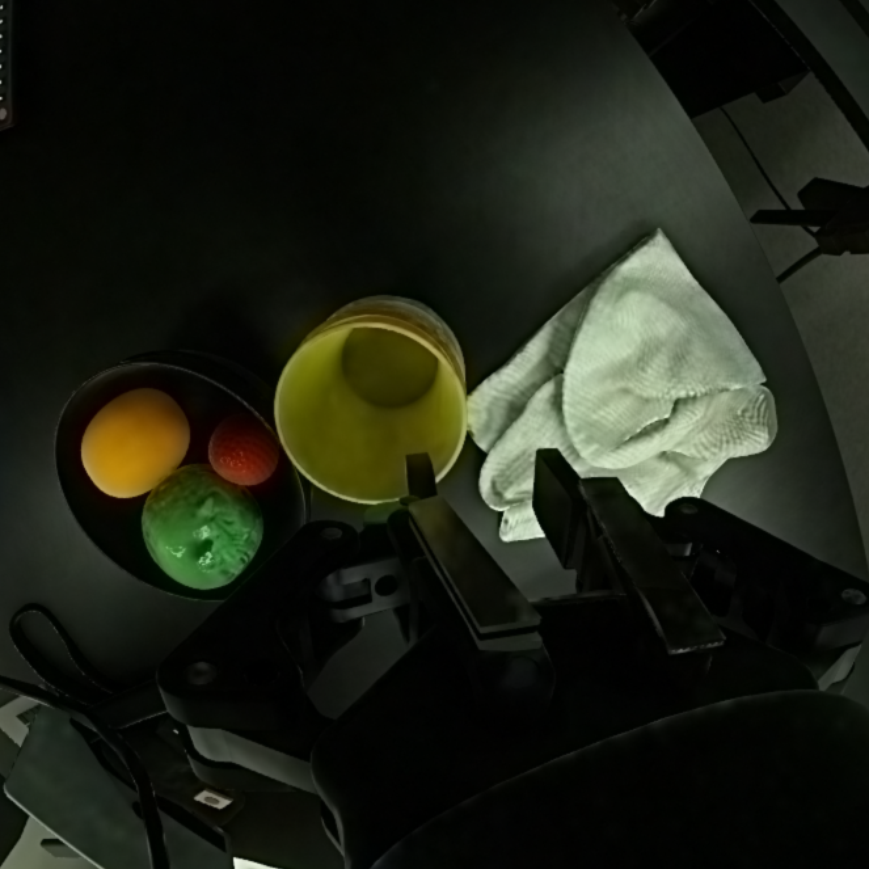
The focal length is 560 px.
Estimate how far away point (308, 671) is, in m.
0.10
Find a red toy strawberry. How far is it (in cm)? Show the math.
Pixel: (249, 451)
Opposite edges: (217, 424), (269, 476)
Span in pixels = √((269 − 217)² + (476 − 424)²) = 74 px
Real span ≈ 4.5 cm
Depth = focal length × real span / span in pixels = 560 × 4.5 / 74 = 34.1 cm
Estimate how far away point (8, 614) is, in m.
0.49
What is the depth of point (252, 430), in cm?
32.6
